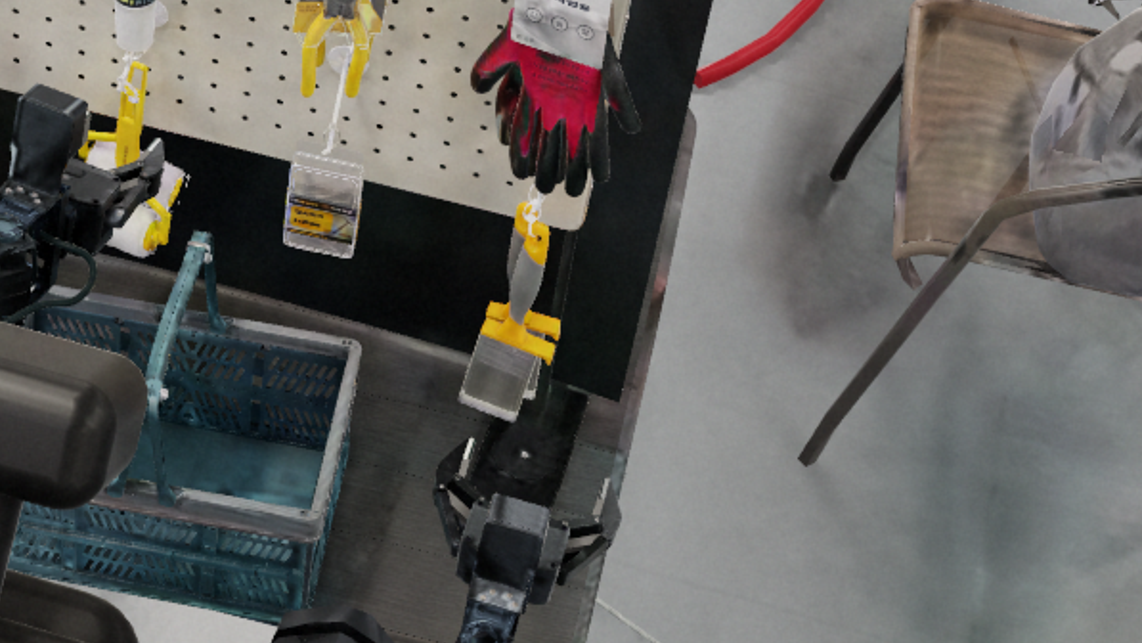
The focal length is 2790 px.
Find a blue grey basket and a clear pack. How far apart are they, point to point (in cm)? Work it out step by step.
Blue grey basket: at (175, 534), depth ≈ 232.6 cm
Clear pack: at (312, 182), depth ≈ 229.5 cm
Gap in the image plane ≈ 31.7 cm
Depth gap = 232.6 - 229.5 = 3.1 cm
Straight-line distance = √(gap in the image plane² + depth gap²) = √(31.7² + 3.1²) = 31.9 cm
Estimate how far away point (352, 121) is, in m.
2.35
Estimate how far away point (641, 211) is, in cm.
241.3
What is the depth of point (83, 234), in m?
2.18
